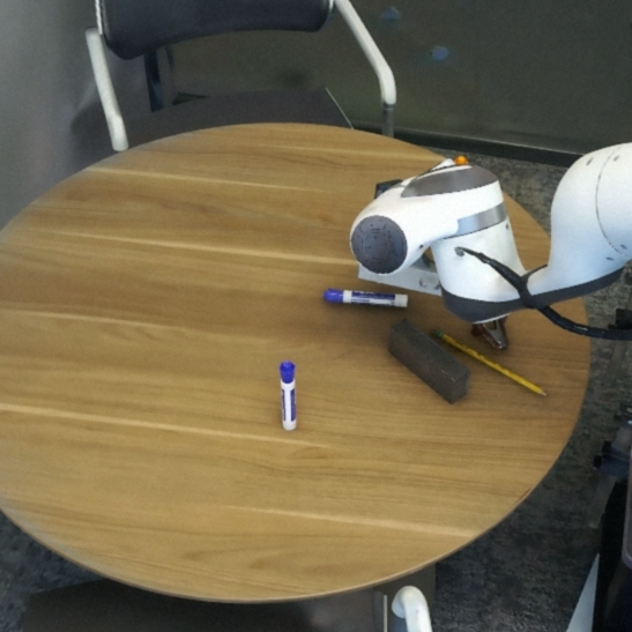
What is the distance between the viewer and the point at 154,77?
2932 mm

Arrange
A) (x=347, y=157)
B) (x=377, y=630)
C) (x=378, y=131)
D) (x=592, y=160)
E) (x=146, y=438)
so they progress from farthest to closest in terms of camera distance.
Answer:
(x=378, y=131), (x=347, y=157), (x=377, y=630), (x=146, y=438), (x=592, y=160)

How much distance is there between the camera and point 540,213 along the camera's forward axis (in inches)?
108.14

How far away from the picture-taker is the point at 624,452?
4.299ft

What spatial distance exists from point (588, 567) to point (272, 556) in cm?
100.7

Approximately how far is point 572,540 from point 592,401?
367 millimetres

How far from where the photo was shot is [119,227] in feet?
5.343

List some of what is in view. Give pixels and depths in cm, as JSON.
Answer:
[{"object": "blue marker", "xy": [289, 423], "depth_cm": 134.1}, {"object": "yellow pencil", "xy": [485, 361], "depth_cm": 142.4}, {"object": "white board eraser", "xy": [451, 381], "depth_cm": 135.1}]

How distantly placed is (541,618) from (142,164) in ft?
3.610

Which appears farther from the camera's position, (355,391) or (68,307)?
(68,307)

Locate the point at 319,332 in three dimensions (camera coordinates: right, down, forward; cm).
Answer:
(0.5, 2.3, 147.1)

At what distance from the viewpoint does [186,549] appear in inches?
48.43

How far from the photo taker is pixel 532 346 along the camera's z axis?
145.1 cm

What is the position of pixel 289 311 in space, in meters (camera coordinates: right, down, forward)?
(-0.038, -0.007, 1.500)

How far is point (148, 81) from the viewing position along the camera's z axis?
2.945m

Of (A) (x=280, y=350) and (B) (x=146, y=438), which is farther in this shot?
(A) (x=280, y=350)

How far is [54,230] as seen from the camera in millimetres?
1624

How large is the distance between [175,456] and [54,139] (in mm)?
1340
